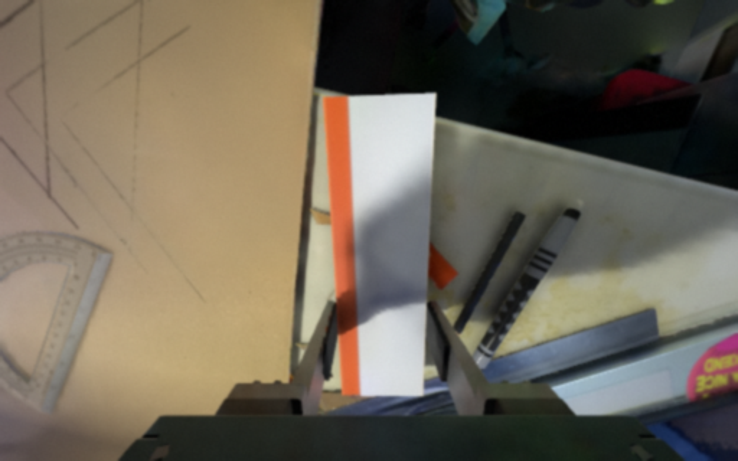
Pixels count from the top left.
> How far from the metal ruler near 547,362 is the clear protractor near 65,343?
~14.2 inches
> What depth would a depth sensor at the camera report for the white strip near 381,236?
About 5.5 inches.
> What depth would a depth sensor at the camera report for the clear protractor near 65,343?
The camera is 6.7 inches from the clear protractor near 65,343.
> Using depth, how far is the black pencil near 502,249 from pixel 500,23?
Best guess: 41.0 inches.
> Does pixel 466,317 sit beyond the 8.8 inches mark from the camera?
No
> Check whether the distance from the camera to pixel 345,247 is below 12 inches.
Yes
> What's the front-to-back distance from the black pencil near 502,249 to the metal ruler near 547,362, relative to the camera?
Close to 1.0 inches.
